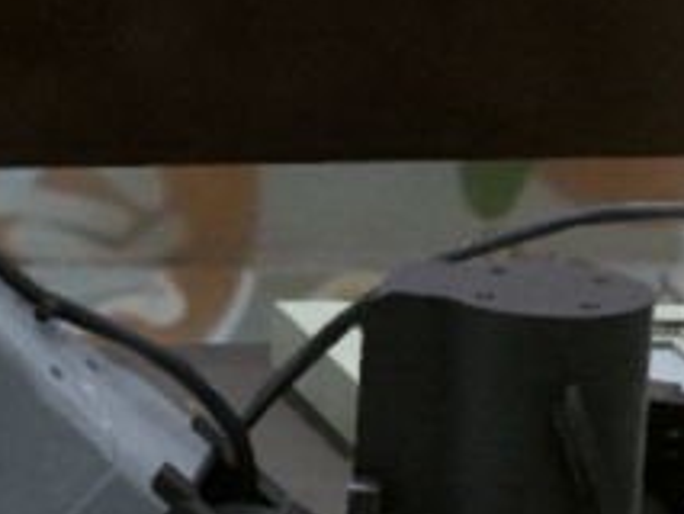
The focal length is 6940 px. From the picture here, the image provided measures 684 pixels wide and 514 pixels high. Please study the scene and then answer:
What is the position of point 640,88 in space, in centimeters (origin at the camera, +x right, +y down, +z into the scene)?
(9.1, -5.2, 212.3)

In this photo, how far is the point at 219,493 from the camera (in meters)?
1.792

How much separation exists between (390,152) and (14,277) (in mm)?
362

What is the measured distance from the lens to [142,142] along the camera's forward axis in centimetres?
208.9

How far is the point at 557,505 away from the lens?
1733mm

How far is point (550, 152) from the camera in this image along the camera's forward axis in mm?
2121

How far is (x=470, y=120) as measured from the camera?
2.113 metres

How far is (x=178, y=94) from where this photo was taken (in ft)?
6.851

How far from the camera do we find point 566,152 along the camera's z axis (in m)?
2.123

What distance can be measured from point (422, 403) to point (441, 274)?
0.036 m

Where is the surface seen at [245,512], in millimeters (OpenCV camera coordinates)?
(-25, 66, 1783)

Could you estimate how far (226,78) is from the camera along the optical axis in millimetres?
2091

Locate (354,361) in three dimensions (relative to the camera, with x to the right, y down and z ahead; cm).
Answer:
(0.4, 3.0, 200.8)

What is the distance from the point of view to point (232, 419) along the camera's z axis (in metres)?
1.781
